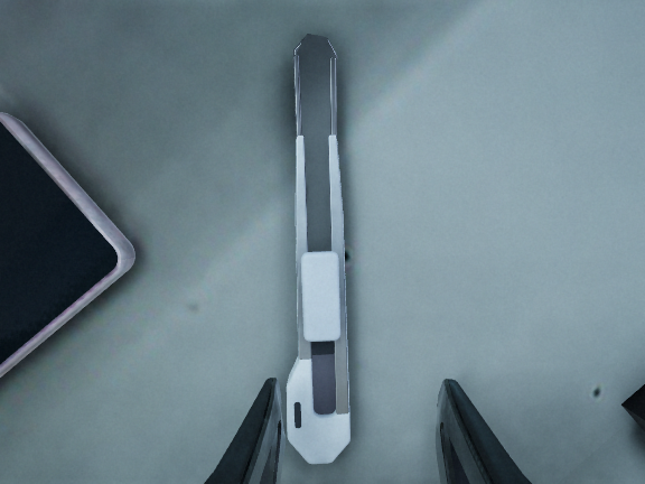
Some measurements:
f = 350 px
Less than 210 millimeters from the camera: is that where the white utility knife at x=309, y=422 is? Yes
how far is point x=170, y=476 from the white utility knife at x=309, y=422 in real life That's roughly 69 millimeters.
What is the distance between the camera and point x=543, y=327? 147 millimeters, roughly.
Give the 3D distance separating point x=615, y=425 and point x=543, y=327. Best guess: 57 millimeters.
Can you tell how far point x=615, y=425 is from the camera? 151 millimeters.
